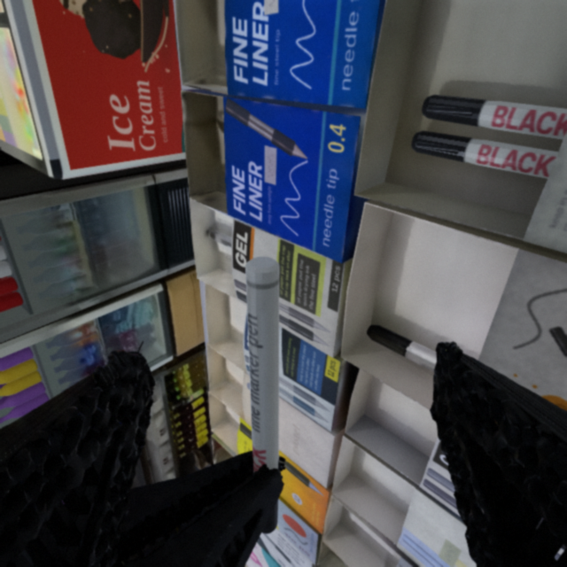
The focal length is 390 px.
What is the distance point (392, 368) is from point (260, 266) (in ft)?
0.478

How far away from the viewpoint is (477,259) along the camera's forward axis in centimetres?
18.9

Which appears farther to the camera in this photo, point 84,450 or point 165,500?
point 165,500

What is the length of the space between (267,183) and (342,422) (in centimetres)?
18.2

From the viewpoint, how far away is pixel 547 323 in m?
0.145

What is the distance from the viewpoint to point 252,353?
123mm

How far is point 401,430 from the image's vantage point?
26.3 cm

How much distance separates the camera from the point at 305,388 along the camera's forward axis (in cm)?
28.4

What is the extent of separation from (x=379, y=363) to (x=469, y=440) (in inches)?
5.87

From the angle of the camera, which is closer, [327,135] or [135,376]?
[135,376]

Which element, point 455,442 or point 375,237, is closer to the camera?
point 455,442

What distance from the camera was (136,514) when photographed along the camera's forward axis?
0.122 m

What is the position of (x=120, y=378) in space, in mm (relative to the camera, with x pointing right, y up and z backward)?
(-35, -20, -83)

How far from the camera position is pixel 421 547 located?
25.5cm

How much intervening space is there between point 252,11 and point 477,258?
0.545 ft

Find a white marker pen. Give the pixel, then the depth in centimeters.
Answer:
(477, 150), 16.2 centimeters

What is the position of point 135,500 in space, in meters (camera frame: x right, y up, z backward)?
(-0.048, -0.071, -0.126)

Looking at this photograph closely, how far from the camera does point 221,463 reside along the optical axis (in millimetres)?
147
